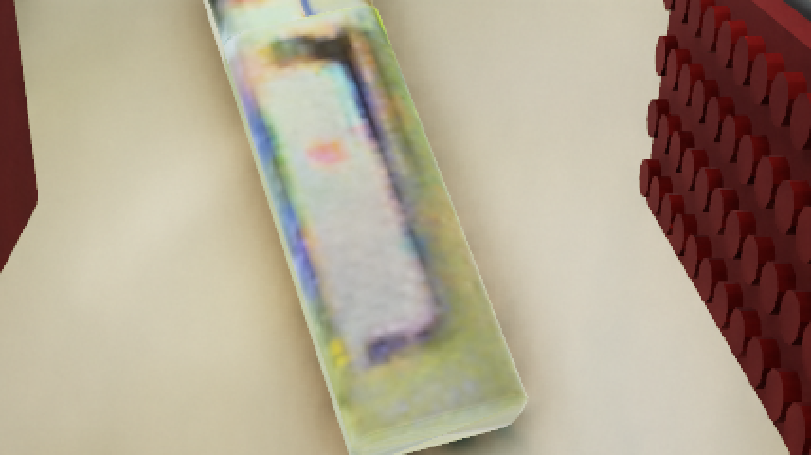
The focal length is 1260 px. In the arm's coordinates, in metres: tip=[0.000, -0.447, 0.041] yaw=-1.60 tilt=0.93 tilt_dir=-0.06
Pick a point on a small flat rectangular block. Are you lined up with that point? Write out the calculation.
Small flat rectangular block: pixel (391, 226)
Where the gripper would land, going straight down: (308, 433)
Gap right in the image ≈ 0.011 m
Gap up in the image ≈ 0.027 m
Image right, in the arm's axes = (cos(yaw), sin(yaw)) = (cos(-1.60), sin(-1.60)) = (-0.029, -1.000)
Image up, in the arm's axes = (-sin(yaw), cos(yaw)) = (1.000, -0.029)
Move = gap right × image right + gap up × image up = 0.011 × (-0.029, -1.000) + 0.027 × (1.000, -0.029) = (0.027, -0.012) m
New position = tip + move = (0.000, -0.447) + (0.027, -0.012) = (0.027, -0.459) m
Length of the move = √(0.027² + (-0.012)²) = 0.030 m
Lined up (within 0.02 m)? 0.030 ≥ 0.02, so no
